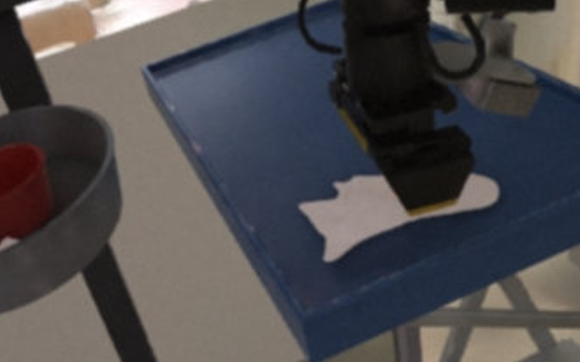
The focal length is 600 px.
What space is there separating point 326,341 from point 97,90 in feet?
2.440

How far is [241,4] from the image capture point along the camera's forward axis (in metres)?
1.078

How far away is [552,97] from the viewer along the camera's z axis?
0.617m

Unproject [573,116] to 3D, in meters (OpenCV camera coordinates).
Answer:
(0.247, -0.061, 0.589)

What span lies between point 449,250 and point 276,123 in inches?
9.66

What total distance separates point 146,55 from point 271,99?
44.7 centimetres

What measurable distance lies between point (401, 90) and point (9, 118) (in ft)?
1.000

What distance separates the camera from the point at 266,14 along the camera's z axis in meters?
1.112

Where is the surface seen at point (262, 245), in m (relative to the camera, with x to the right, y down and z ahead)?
(-0.024, 0.050, 0.494)

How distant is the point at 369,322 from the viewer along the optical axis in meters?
0.461

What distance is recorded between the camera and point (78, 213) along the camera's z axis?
0.361 metres

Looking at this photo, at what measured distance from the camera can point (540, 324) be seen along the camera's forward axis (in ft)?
1.976

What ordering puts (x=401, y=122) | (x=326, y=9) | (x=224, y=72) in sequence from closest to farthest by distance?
(x=401, y=122), (x=224, y=72), (x=326, y=9)

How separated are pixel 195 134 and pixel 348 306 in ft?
0.944

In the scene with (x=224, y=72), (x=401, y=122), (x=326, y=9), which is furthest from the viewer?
(x=326, y=9)

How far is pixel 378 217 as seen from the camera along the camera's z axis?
0.505m

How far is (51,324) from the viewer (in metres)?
1.269

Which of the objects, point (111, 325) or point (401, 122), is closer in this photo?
point (401, 122)

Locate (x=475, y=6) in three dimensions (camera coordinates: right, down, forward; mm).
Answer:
(109, -106, 378)

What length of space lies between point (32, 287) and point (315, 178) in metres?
0.282

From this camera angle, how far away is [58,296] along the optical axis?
1239mm

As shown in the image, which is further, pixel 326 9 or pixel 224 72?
pixel 326 9
